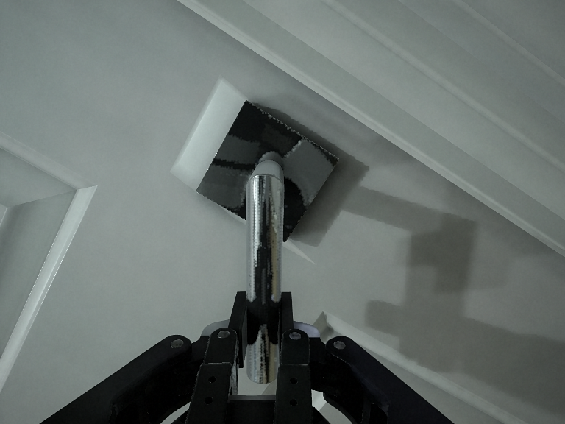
The camera's distance to pixel x=281, y=59 comes out to 13 cm.
The range from the camera to pixel x=26, y=330 is 25 cm.
The distance from the camera to pixel x=544, y=375 is 25 cm.
Measured in 3D, the distance from pixel x=285, y=168 to pixel x=282, y=408 is 13 cm.
As for pixel x=285, y=168 and pixel x=108, y=419, the farther away is pixel x=285, y=168.
Pixel x=282, y=408 has a depth from the camera of 10 cm.
